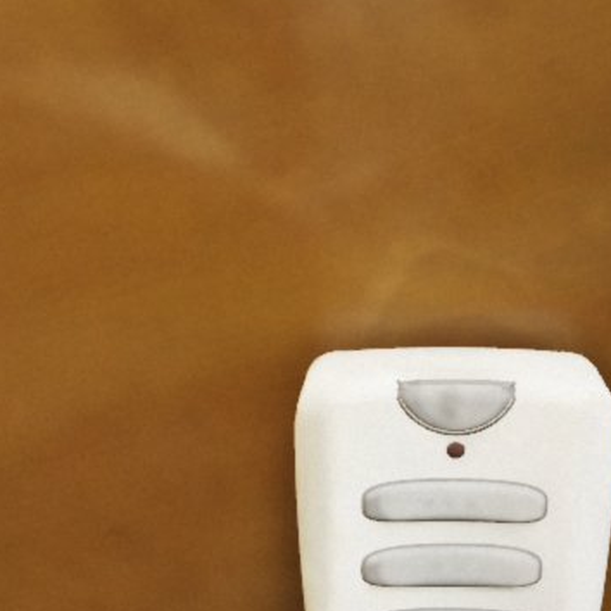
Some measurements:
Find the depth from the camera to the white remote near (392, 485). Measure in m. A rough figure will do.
It's 0.12 meters away.
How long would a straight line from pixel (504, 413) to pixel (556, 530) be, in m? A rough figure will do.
About 0.02 meters.
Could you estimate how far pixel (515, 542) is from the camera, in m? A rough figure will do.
It's about 0.12 meters away.
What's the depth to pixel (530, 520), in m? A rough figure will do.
Around 0.11 meters.
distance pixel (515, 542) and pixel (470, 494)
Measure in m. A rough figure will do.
0.01 meters
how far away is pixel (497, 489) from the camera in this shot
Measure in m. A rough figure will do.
Roughly 0.11 meters.
